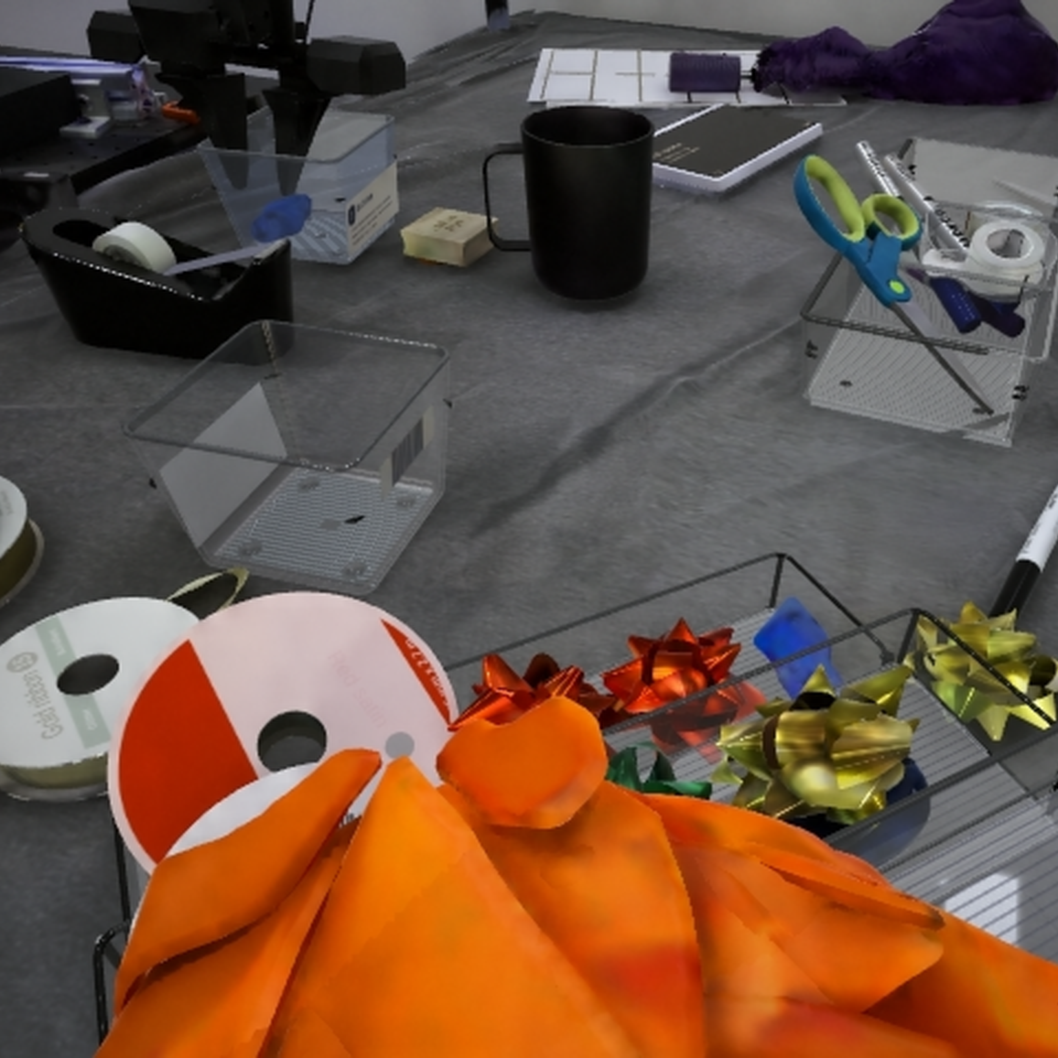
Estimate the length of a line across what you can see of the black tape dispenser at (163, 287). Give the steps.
Physical size ~ 14.3 cm
Edges: (37, 270), (292, 306)
Size in the image = sqrt((292 - 37)**2 + (306 - 270)**2) = 258 px
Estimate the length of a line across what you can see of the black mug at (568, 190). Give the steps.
Physical size ~ 12.5 cm
Edges: (568, 105), (568, 299)
Size in the image = 299 - 105 = 194 px
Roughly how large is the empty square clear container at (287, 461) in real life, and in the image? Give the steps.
Physical size ~ 13.2 cm
Edges: (121, 429), (445, 476)
Size in the image = sqrt((445 - 121)**2 + (476 - 429)**2) = 327 px
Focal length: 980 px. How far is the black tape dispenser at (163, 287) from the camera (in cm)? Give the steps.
Depth = focal length * physical size / size in the image = 980 * 14.3 / 258 = 54.3 cm
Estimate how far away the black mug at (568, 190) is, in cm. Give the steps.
Depth = focal length * physical size / size in the image = 980 * 12.5 / 194 = 63.1 cm
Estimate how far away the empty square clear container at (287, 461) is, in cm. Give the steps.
Depth = focal length * physical size / size in the image = 980 * 13.2 / 327 = 39.6 cm
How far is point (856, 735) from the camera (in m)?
0.265
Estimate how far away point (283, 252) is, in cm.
54.3
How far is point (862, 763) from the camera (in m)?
0.254
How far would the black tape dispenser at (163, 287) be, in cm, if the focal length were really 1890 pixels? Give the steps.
Depth = focal length * physical size / size in the image = 1890 * 14.3 / 258 = 104.8 cm
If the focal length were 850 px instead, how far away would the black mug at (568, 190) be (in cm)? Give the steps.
Depth = focal length * physical size / size in the image = 850 * 12.5 / 194 = 54.8 cm
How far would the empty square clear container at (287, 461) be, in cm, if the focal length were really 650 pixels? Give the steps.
Depth = focal length * physical size / size in the image = 650 * 13.2 / 327 = 26.2 cm
